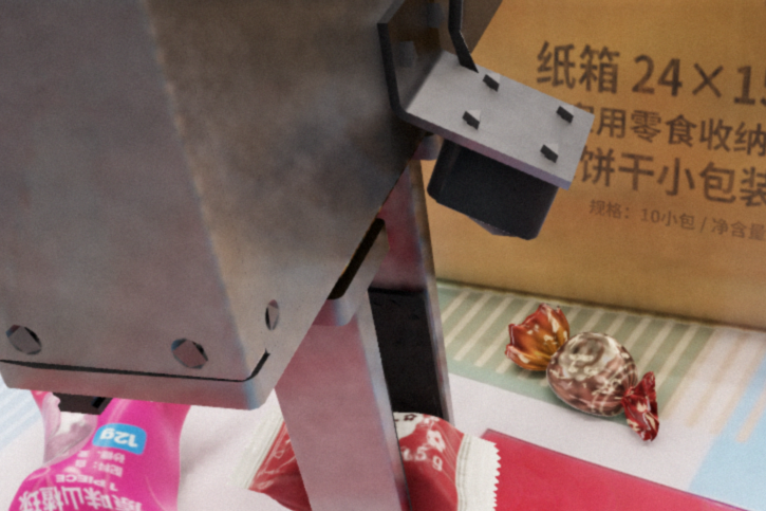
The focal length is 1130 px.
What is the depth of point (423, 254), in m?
0.268
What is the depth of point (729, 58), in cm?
33.0
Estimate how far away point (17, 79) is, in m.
0.138
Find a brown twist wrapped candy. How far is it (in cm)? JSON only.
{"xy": [581, 381], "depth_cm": 36.4}
